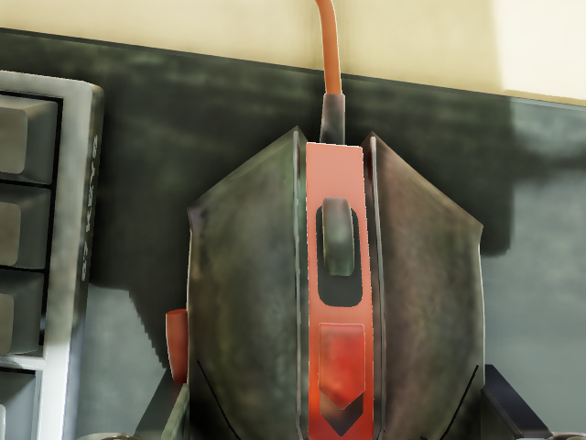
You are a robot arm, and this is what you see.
Question: How far would I have to move to get from the black computer mouse at pixel column 312, row 277 to the orange-red mouse cable at pixel column 330, row 42 in a straight line?
Answer: 5.2 cm.

Question: For this image, is the camera closer to the spot at column 196, row 428 or not, when compared with the spot at column 417, row 135?
Answer: Yes.

Question: Which is closer to where the photo was taken from, the spot at column 131, row 114 or the black computer mouse at pixel column 312, row 277?
Answer: The black computer mouse at pixel column 312, row 277.

Question: How far away from the viewer does the orange-red mouse cable at pixel column 330, row 42 sit?
Answer: 13.8 cm.

Question: the spot at column 398, row 330 or the spot at column 472, row 58 nearer to camera
Answer: The spot at column 398, row 330.

Question: What is the Euclidean distance between the spot at column 472, row 58 and the spot at column 131, row 114?
Answer: 8.5 cm.

Question: Give me the direct distance from the spot at column 196, row 428 to the spot at column 10, row 59.
Answer: 9.8 cm.

Question: how about the spot at column 10, row 59, is it farther than 8 cm from the camera
Answer: Yes.

